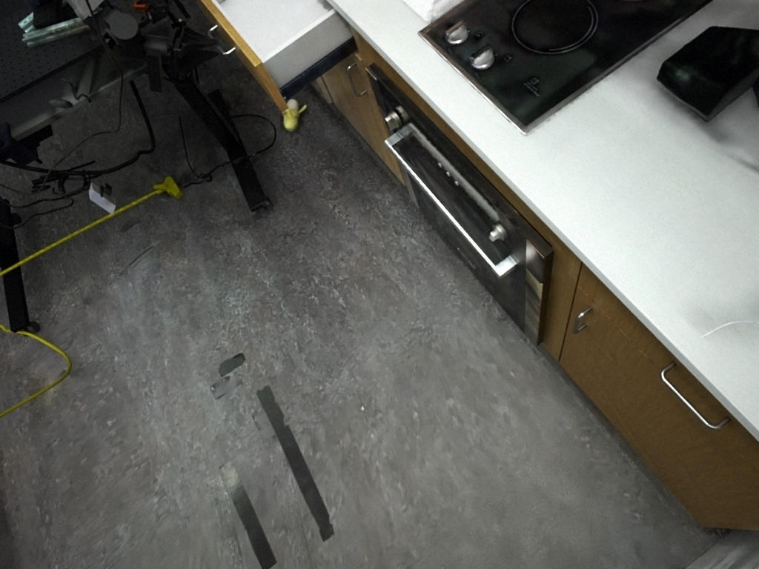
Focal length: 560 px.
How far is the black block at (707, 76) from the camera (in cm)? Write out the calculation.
Actual span ≈ 13.9 cm
Endpoints: (707, 28), (707, 122)
Apparent span = 122 − 28 = 94 px
Distance = focal length × actual span / apparent span = 560 × 13.9 / 94 = 82.8 cm
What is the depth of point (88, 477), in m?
1.839
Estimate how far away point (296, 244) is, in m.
1.986
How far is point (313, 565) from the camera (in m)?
1.578
